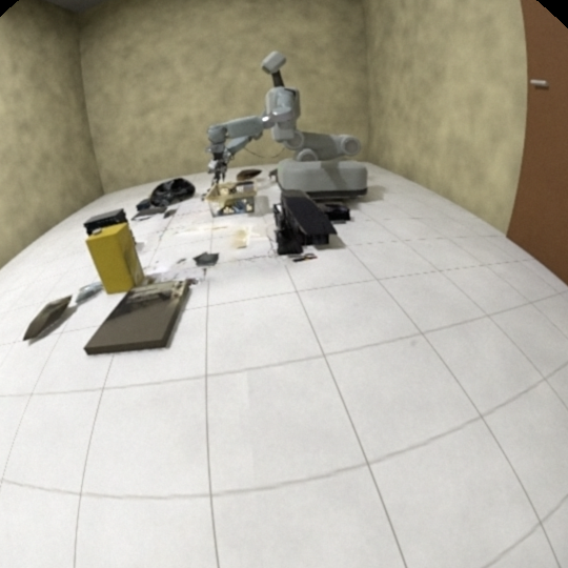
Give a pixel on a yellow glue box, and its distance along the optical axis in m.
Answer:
(120, 272), 0.966 m

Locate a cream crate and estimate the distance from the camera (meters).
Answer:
(220,201), 1.654 meters

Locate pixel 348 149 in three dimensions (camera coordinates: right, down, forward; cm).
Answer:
(45.1, -94.6, 177.9)

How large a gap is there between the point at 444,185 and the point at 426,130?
1.924 ft

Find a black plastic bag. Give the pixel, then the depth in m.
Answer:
(177, 190), 2.116 m

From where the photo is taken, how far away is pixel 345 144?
1757 mm

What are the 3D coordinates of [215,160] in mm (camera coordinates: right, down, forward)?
(-371, -686, 1409)

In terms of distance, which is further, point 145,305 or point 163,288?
point 163,288

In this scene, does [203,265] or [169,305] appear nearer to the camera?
[169,305]

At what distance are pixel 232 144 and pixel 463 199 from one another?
181.0 centimetres

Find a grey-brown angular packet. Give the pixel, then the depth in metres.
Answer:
[40,325], 0.784 metres

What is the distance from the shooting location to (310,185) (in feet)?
5.610

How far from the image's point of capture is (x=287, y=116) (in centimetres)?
122.5

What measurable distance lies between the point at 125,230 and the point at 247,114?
3132 mm

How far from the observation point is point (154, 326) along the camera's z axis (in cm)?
76.5

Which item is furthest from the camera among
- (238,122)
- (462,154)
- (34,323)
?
(462,154)

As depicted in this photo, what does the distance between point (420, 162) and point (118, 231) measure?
2.623 meters

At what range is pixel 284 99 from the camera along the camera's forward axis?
133.4cm

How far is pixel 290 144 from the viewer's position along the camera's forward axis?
172.5 cm

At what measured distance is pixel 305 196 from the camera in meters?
1.248

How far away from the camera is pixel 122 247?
92.8 cm
